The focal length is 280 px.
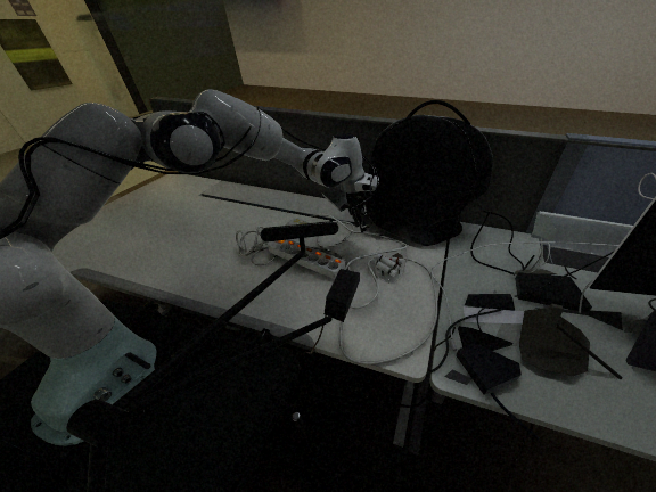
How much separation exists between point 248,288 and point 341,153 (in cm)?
54.5

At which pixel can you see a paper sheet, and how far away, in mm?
(517,316), 776 mm

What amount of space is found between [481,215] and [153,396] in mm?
1197

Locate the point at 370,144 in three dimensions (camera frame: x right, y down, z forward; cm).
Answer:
(19.2, -43.0, 114.5)

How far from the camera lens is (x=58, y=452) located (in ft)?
1.989

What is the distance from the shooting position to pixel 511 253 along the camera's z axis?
0.988 metres

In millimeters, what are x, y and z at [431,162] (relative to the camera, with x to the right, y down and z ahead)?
(360, -288, 899)

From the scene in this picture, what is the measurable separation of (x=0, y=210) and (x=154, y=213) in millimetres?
983

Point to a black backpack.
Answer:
[421, 149]

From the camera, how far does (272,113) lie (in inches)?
49.72

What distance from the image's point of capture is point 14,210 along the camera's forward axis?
0.504 metres

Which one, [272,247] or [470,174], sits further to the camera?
[272,247]

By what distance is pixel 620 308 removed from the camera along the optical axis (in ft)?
2.463

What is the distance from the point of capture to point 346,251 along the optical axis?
43.07 inches

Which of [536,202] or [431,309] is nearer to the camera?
[431,309]

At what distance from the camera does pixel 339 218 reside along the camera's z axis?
127.7 cm

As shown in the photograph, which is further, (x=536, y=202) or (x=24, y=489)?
(x=536, y=202)

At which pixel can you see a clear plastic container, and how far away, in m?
(390, 276), 0.920 m

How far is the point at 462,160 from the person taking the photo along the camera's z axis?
0.877 meters

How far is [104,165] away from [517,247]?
4.058ft
